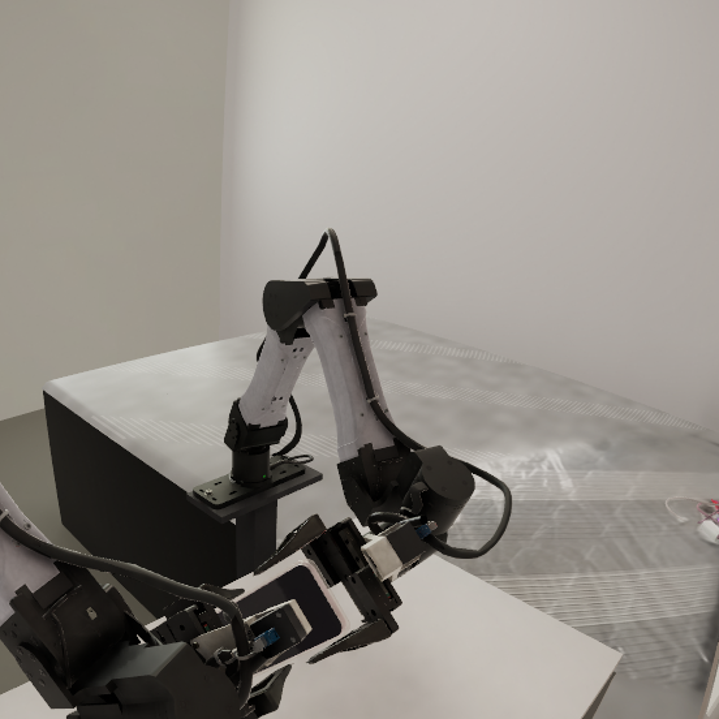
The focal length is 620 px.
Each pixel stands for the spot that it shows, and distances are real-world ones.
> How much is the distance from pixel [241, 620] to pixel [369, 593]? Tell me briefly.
The 3D distance between pixel [241, 620] and pixel [369, 593] comes to 7.0in.
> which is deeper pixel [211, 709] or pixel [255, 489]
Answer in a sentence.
Between pixel [255, 489] and pixel [211, 709], the one that lies farther from the camera is pixel [255, 489].
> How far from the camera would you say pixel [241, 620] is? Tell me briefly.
From the viewpoint of this photo, pixel [241, 620] is 15.6in away.
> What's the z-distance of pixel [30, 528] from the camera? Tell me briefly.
The camera sees pixel [30, 528] at a depth of 14.9in.
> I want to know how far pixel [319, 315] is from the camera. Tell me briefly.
The camera sees pixel [319, 315] at a depth of 27.5in.
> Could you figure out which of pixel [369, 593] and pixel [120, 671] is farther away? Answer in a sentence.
In terms of distance to the camera, between pixel [369, 593] and pixel [120, 671] the larger belongs to pixel [369, 593].
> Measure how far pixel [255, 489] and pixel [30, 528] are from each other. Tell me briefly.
The estimated distance from pixel [30, 528] to pixel [255, 489] is 23.9in.
